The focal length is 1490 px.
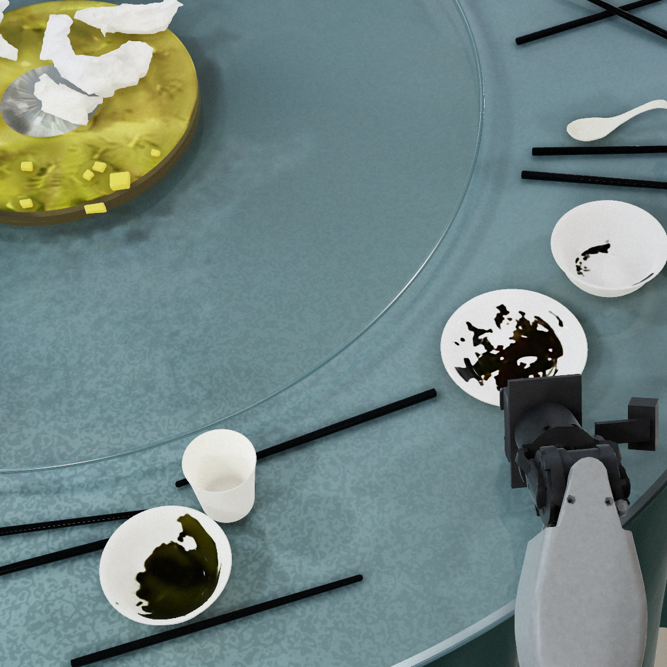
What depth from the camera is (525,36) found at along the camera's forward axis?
1738 mm

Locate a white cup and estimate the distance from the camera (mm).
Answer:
(223, 477), 1410 mm

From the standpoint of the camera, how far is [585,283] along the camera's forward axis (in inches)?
57.95

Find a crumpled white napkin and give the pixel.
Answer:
[154,12]

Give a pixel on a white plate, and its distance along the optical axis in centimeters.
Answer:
[506,346], 148.3 centimeters

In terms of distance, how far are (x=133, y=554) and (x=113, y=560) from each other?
2.7cm

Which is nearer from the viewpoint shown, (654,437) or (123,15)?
(654,437)

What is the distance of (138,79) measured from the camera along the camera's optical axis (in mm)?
1698

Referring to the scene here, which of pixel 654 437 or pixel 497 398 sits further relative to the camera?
pixel 497 398

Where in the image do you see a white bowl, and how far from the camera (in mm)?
(177, 580), 1349 mm

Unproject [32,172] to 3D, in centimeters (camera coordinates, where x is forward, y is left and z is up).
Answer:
(163.0, 32.8, 17.6)

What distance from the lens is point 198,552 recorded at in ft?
4.455

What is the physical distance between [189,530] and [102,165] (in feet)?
1.522

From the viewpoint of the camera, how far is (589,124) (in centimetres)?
165.4

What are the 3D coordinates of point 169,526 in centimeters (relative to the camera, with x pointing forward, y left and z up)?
(135.7, 15.0, -17.6)

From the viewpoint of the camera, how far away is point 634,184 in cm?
159.7

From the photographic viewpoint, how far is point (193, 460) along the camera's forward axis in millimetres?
1369

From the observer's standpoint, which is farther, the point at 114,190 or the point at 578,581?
the point at 114,190

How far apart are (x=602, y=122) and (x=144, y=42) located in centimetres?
53.7

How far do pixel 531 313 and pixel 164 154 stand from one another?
0.444m

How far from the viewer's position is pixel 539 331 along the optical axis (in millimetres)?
1490
